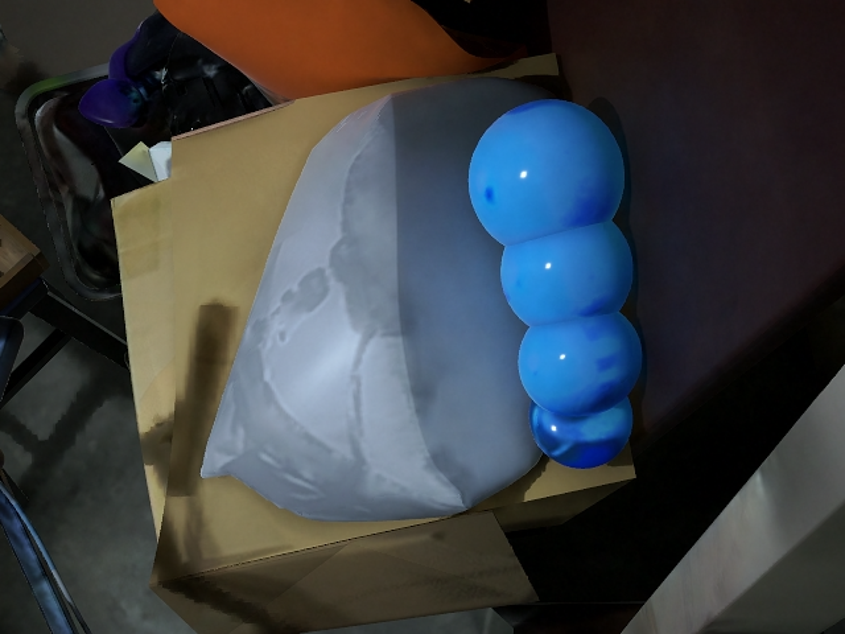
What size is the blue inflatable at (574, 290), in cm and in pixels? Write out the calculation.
Actual span ≈ 36.3 cm
Endpoints: (527, 103), (617, 454)
Apparent span = √((617 - 527)² + (454 - 103)²) = 362 px
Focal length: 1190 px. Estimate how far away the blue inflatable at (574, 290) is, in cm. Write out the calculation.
Depth = focal length · actual span / apparent span = 1190 · 36.3 / 362 = 119.3 cm
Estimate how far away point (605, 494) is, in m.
1.393
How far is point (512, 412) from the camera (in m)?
1.235
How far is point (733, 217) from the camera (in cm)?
89.1
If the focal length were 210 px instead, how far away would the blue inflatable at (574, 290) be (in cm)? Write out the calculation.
Depth = focal length · actual span / apparent span = 210 · 36.3 / 362 = 21.1 cm
